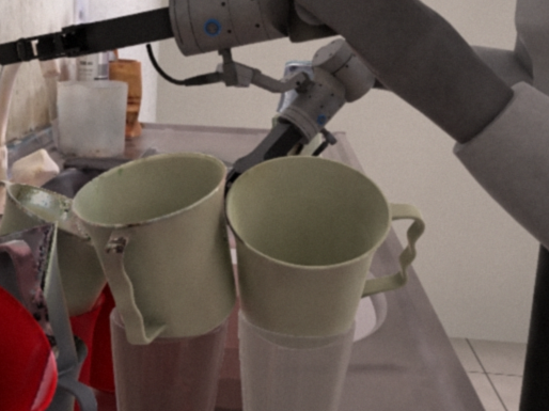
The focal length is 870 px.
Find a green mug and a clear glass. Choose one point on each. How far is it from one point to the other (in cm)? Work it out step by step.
Green mug: at (292, 279), depth ≈ 44.9 cm
Clear glass: at (301, 383), depth ≈ 49.0 cm
Difference in the image plane ≈ 6.5 cm
Depth difference = 49.0 - 44.9 = 4.1 cm
Straight-line distance = sqrt(difference in the image plane^2 + depth difference^2) = sqrt(6.5^2 + 4.1^2) = 7.7 cm
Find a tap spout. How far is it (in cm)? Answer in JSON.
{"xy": [5, 75], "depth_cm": 102.6}
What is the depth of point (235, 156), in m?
1.577
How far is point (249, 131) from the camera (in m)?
1.852
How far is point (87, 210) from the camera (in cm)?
49.5
